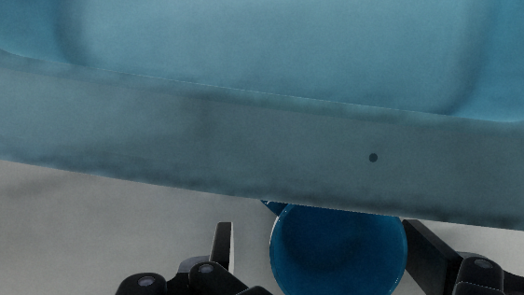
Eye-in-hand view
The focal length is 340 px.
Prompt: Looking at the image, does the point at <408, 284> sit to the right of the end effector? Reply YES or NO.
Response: YES

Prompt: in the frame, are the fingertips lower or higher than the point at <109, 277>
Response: The fingertips are higher in the frame.

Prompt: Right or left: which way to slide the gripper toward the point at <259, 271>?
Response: Compared with the jaws, the point at <259, 271> is off to the left.

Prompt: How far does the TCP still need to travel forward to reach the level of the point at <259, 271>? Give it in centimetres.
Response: Looking down the gripper's axis, the fingertips are behind the point at <259, 271> by 1.0 cm.

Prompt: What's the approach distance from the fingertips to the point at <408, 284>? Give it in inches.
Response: The point at <408, 284> lies ahead of the gripper tips, along the gripper axis, by 0.2 in.

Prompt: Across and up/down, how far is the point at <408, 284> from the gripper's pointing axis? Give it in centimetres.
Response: In the gripper's own frame, pointing the fingers straight at the point at <408, 284> calls for a shift of 5.6 cm right and 3.7 cm down.

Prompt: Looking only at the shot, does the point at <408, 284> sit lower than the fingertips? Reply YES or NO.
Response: YES.

